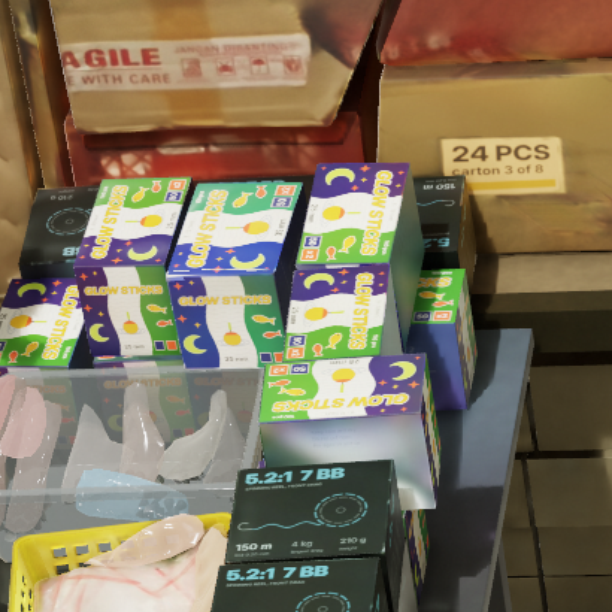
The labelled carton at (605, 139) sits 3.86 m from the camera.
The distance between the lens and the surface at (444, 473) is 3.72 m.
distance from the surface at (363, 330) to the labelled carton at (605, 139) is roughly 0.38 m
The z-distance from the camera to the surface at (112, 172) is 3.97 m.
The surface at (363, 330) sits 3.58 m from the camera.
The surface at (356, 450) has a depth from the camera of 3.50 m.
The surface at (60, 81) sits 3.96 m from the camera.
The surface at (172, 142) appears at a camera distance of 3.94 m.
